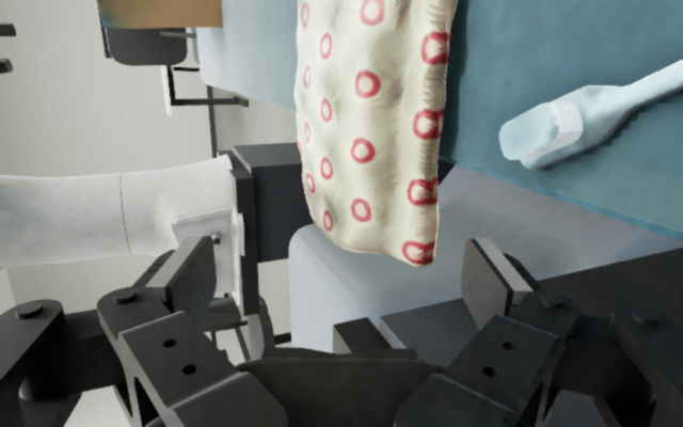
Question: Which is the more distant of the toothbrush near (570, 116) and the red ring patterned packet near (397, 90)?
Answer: red ring patterned packet

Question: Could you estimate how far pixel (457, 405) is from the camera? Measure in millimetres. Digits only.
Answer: 62

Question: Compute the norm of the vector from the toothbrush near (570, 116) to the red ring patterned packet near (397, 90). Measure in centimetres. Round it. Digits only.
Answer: 7

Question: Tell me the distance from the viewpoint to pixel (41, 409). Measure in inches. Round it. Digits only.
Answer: 4

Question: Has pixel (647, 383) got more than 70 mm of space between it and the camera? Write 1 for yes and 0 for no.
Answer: 1

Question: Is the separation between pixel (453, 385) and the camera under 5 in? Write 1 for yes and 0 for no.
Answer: 1

